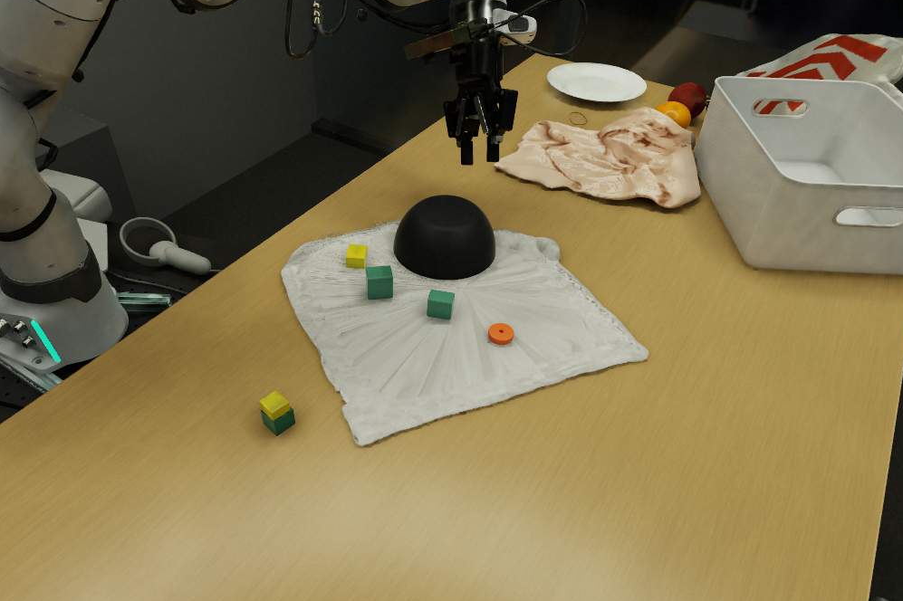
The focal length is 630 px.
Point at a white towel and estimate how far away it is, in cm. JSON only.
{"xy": [553, 341], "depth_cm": 89.3}
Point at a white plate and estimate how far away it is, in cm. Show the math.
Location: (620, 82)
Edge pixels: (547, 78), (646, 87)
Size in the image = √((646 − 547)² + (87 − 78)²) = 99 px
Actual size ≈ 22.8 cm
Distance = focal length × actual size ÷ size in the image = 630 × 22.8 ÷ 99 = 145.1 cm
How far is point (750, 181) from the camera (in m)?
1.02
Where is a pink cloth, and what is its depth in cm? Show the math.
Location: (586, 165)
Edge pixels: (522, 137), (695, 163)
Size in the image = √((695 − 522)² + (163 − 137)²) = 175 px
Actual size ≈ 33.2 cm
Distance = focal length × actual size ÷ size in the image = 630 × 33.2 ÷ 175 = 119.5 cm
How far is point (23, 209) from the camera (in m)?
0.75
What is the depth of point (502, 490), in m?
0.72
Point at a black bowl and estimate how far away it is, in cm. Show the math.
Location: (456, 230)
Edge pixels: (396, 231), (495, 243)
Size in the image = √((495 − 396)² + (243 − 231)²) = 100 px
Actual size ≈ 15.7 cm
Distance = focal length × actual size ÷ size in the image = 630 × 15.7 ÷ 100 = 98.9 cm
